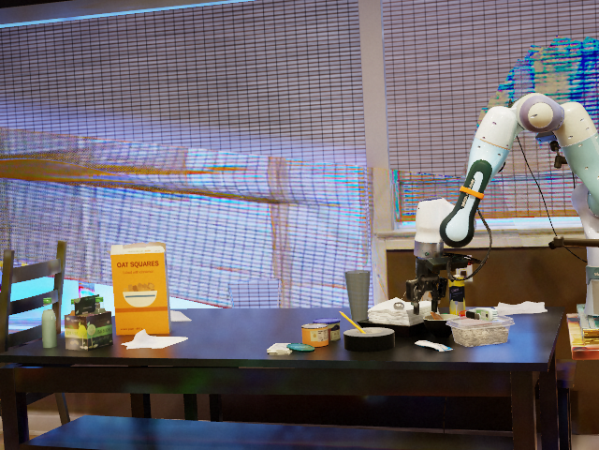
Checking the dark grey disc at (380,339) against the tall cup at (356,304), the one with less depth is the dark grey disc.
The napkin at (162,342) appears at a camera distance of 11 feet.
The camera's distance to the tin can at (314,334) comes out to 10 feet.
The picture puts the spot at pixel (49,378) at a depth of 10 feet.
